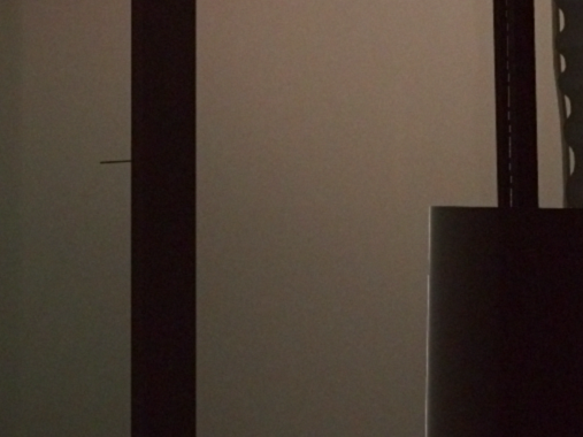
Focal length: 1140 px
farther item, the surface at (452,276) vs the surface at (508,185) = surface at (508,185)
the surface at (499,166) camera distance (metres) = 1.5
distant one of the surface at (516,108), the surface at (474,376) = surface at (516,108)
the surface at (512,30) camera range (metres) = 1.5
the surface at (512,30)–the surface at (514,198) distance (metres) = 0.2
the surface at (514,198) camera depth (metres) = 1.5
